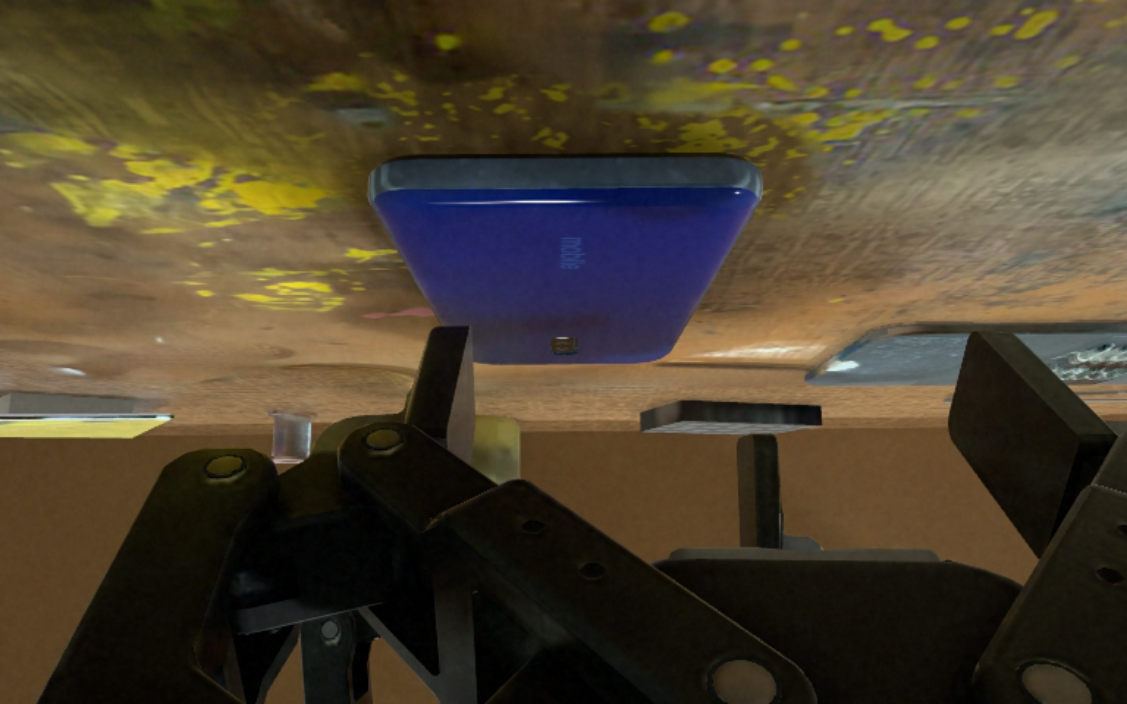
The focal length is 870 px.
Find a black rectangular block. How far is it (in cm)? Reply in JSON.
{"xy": [766, 421], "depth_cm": 49.4}
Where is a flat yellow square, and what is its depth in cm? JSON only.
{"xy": [91, 420], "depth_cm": 45.2}
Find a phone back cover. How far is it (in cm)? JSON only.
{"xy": [597, 257], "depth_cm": 20.1}
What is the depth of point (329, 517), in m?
0.11
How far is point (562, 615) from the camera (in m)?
0.08
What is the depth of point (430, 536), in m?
0.09
